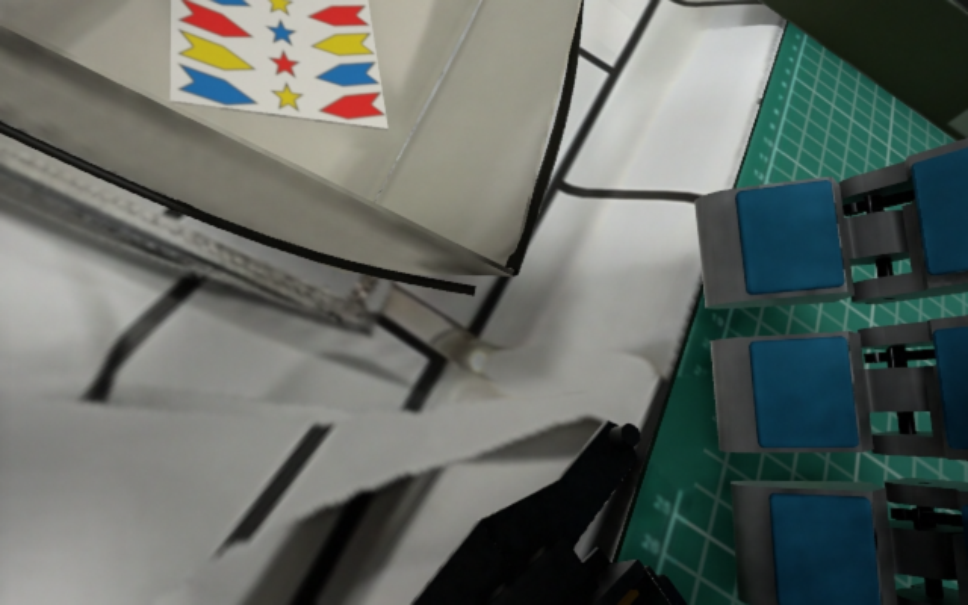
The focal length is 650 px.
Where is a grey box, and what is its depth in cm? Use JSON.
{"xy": [475, 150], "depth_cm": 18.5}
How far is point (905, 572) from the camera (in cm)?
13.0
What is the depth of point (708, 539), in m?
0.151
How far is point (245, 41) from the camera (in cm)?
20.7
